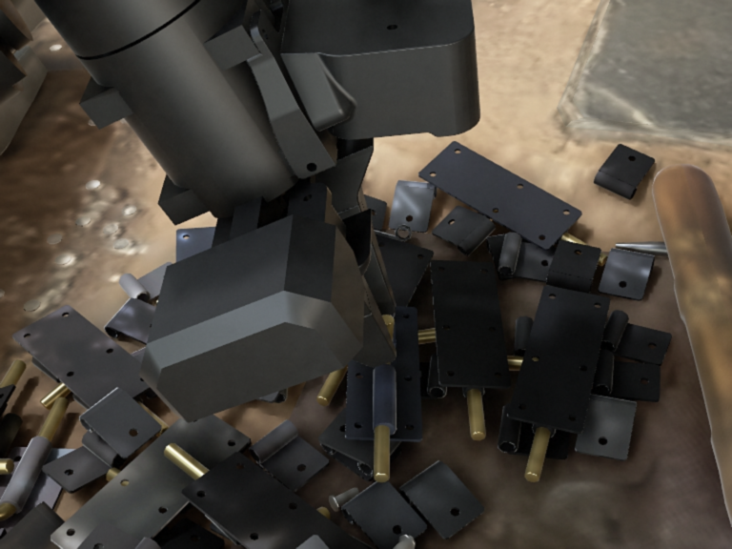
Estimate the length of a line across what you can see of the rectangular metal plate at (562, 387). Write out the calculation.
Actual span ~ 2.8 cm
Edges: (517, 378), (590, 394)
Span in pixels = sqrt((590 - 517)**2 + (394 - 378)**2) = 75 px
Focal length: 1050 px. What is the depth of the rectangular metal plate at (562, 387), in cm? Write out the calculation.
Distance = focal length * actual span / span in pixels = 1050 * 2.8 / 75 = 39.2 cm
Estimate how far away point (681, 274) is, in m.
0.424
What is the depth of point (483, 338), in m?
0.428
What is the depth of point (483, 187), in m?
0.492
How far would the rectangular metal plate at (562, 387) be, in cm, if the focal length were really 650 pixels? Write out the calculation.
Distance = focal length * actual span / span in pixels = 650 * 2.8 / 75 = 24.3 cm
